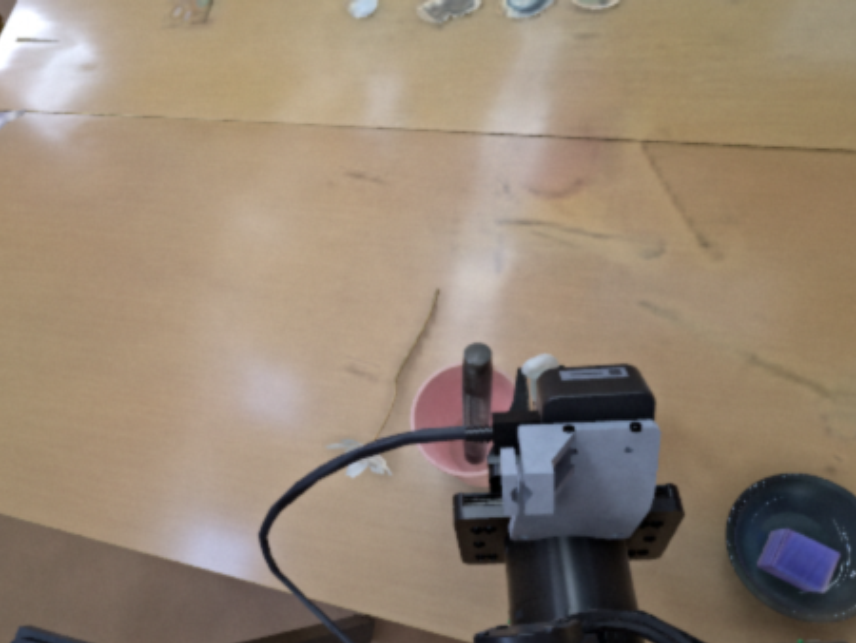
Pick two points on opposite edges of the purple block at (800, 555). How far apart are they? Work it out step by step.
Real size: about 3.1 cm
Edge pixels: (788, 581), (809, 538)
Size in the image = sqrt((809 - 788)^2 + (581 - 538)^2) = 48 px
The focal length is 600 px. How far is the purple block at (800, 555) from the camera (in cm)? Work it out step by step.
Depth = focal length * real size / size in the image = 600 * 3.1 / 48 = 38.8 cm
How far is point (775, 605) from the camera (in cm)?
37.5
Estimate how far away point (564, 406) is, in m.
0.227
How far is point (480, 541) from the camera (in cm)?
29.6
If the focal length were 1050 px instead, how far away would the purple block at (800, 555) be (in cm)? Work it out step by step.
Depth = focal length * real size / size in the image = 1050 * 3.1 / 48 = 67.8 cm
